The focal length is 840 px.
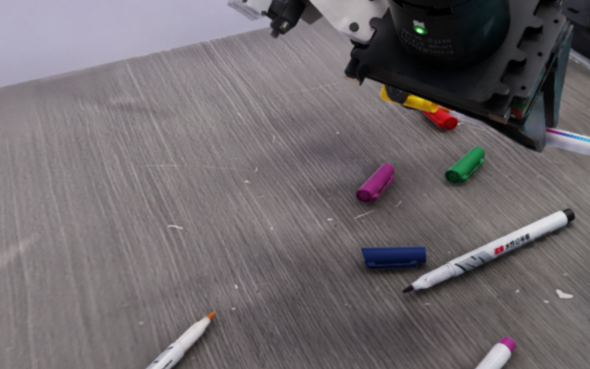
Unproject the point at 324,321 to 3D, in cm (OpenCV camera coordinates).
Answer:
(1.8, 8.3, 50.9)

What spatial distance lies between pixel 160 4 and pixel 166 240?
41.7 centimetres

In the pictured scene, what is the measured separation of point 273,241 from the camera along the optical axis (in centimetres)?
58.5

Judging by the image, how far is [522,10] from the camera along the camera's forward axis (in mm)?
418

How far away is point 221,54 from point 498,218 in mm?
395

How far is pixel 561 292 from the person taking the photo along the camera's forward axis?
0.507m

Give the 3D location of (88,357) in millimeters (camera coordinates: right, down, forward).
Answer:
(-124, 103, 507)

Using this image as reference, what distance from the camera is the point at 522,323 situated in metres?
0.489

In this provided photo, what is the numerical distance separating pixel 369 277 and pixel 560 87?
0.169 meters

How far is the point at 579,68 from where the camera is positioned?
29.71 inches

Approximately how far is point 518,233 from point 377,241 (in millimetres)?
93

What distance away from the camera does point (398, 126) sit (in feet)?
2.303

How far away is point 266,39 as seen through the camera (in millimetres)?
891

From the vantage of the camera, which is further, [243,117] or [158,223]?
[243,117]

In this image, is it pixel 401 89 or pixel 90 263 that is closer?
pixel 401 89

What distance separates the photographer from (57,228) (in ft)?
2.063

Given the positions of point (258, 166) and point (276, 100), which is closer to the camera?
point (258, 166)
